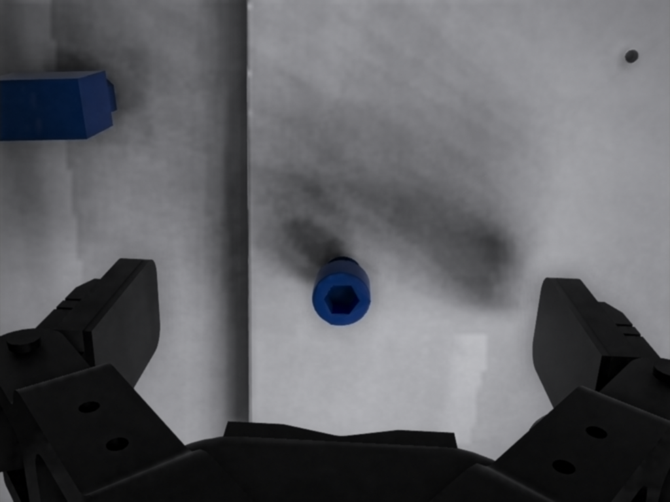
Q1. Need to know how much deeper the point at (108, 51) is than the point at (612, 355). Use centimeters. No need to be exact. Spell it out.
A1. Five centimetres

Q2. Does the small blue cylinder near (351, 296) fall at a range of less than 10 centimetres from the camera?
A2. No

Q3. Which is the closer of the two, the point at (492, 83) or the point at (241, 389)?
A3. The point at (492, 83)

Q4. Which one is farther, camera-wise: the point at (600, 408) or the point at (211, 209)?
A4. The point at (211, 209)

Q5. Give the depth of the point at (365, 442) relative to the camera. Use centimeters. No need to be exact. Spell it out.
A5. Nine centimetres

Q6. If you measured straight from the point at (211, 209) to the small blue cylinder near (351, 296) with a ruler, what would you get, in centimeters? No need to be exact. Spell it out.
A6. Four centimetres

